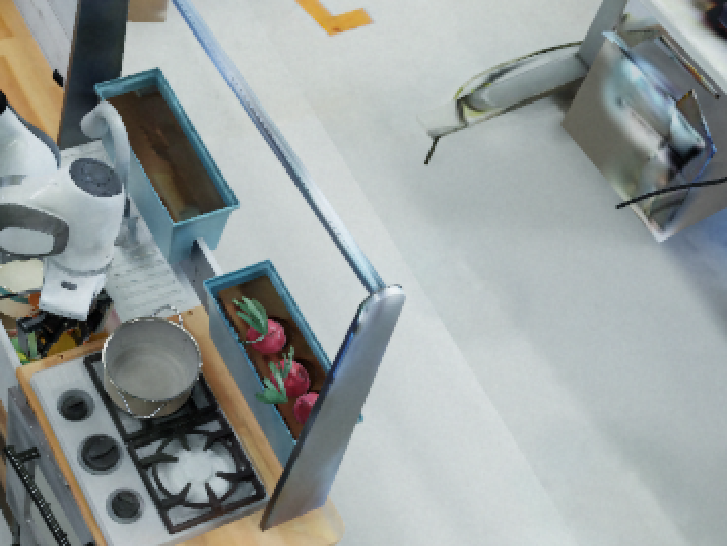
depth from camera for the oven door at (59, 514)
2.08 metres

Camera-to-teal planter at (161, 153) range?
2.07 metres

How far from the camera would you say the metal cooking pot at (141, 374) is?
1.99 metres

What's nearer the camera in this picture, the spot at pixel (681, 445) or the spot at pixel (208, 480)?
The spot at pixel (208, 480)

Camera distance of the spot at pixel (476, 51)?
3.35 metres

If I drew a straight line from the teal planter at (161, 153) to the metal cooking pot at (141, 374), how long would it be?
0.31 metres

How far are the oven door at (59, 514) and the spot at pixel (208, 480) from each other?
0.27 metres

